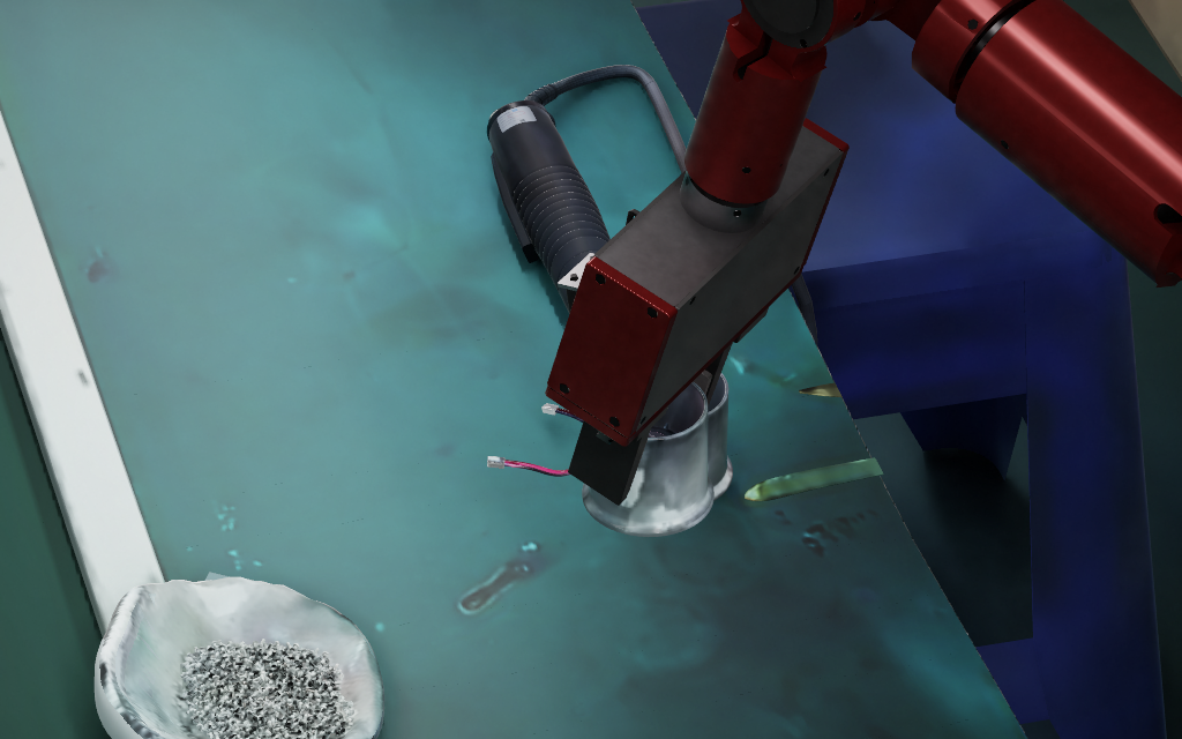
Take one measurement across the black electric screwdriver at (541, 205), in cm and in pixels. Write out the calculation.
Physical size ≈ 4.4 cm
Opposite edges: (510, 220), (587, 185)
Apparent size = √((587 - 510)² + (220 - 185)²) = 85 px
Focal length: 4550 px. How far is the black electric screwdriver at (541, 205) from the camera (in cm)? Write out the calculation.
Distance = focal length × physical size / apparent size = 4550 × 4.4 / 85 = 235.5 cm
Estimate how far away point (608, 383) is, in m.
1.94
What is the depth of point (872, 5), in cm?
186.1
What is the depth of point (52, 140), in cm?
244.7
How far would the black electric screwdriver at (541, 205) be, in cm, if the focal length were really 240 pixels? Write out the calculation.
Distance = focal length × physical size / apparent size = 240 × 4.4 / 85 = 12.4 cm
